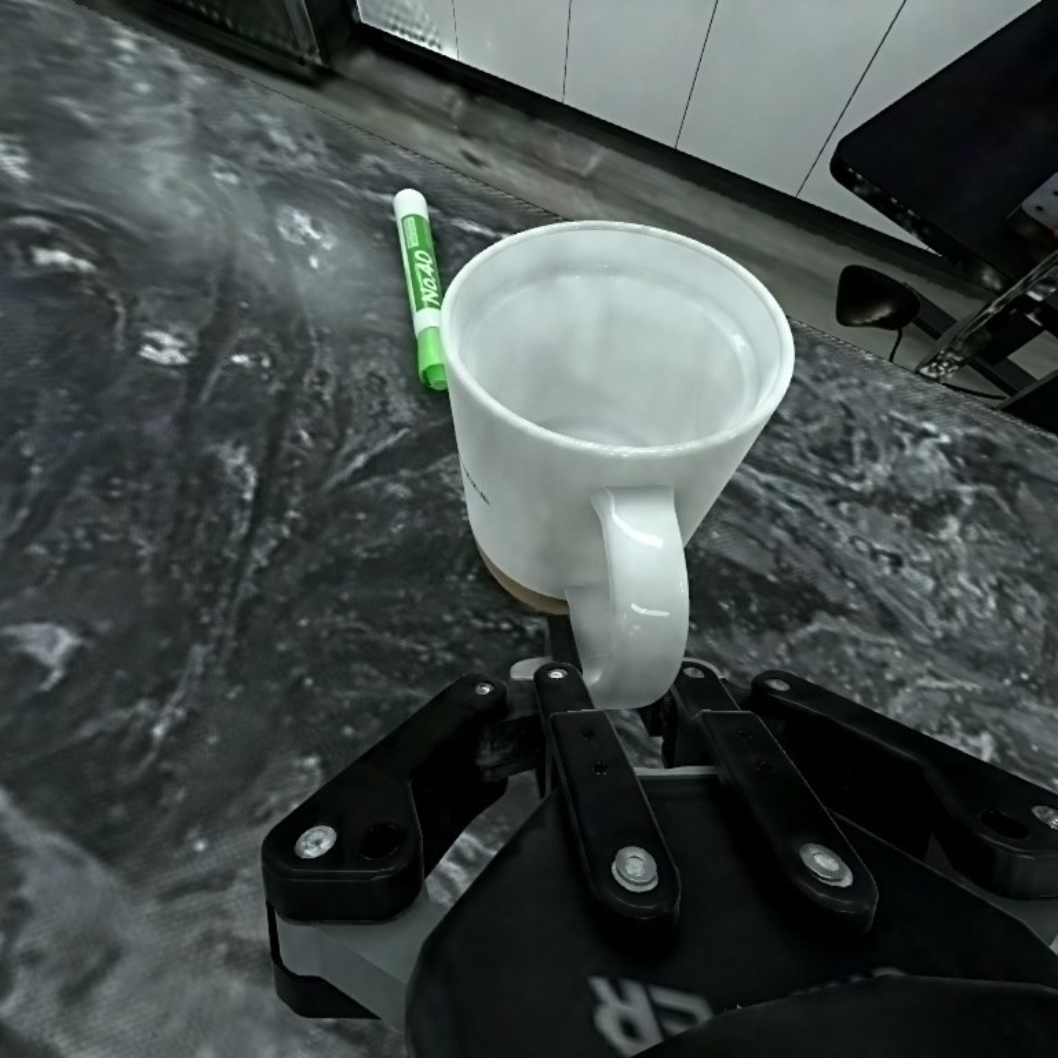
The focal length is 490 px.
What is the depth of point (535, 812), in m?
0.084
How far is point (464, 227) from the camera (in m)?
0.285
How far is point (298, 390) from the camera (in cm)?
24.7
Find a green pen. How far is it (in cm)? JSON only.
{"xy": [423, 298], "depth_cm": 24.6}
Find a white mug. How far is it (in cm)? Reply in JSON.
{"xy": [568, 489], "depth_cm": 11.4}
